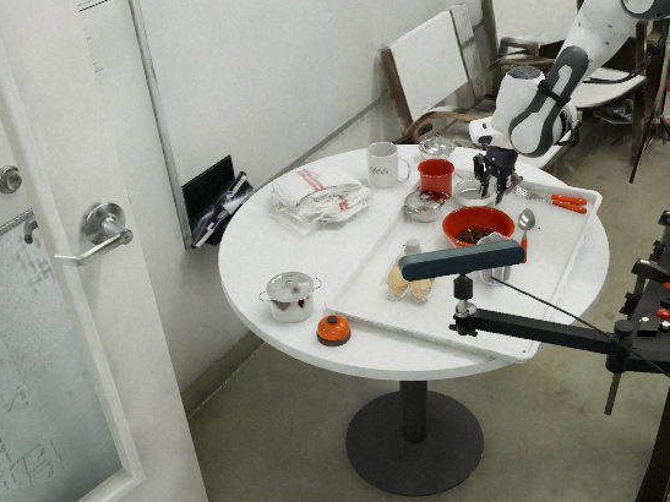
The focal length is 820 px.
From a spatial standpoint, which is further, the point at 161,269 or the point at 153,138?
the point at 161,269

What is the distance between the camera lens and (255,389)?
8.475 ft

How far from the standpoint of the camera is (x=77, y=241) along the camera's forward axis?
1567 mm

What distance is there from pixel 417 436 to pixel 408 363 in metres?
0.772

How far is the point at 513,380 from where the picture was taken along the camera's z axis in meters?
2.528

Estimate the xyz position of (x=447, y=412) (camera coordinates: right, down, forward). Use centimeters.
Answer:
(33.6, 48.0, 241.8)

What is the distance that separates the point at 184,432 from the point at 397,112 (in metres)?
1.429

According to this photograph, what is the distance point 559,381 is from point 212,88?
1352 mm

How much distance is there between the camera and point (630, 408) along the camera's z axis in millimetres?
2394

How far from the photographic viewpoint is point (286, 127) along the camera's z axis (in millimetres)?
2527

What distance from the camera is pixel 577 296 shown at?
171.8 cm

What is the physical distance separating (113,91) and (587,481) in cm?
158.3

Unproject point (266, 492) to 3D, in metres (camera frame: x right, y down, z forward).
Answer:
(-0.190, 0.669, 2.250)

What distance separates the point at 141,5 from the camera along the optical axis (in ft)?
6.321

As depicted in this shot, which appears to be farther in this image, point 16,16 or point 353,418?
point 353,418

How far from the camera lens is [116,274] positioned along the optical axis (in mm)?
1664

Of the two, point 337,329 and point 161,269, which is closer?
point 337,329
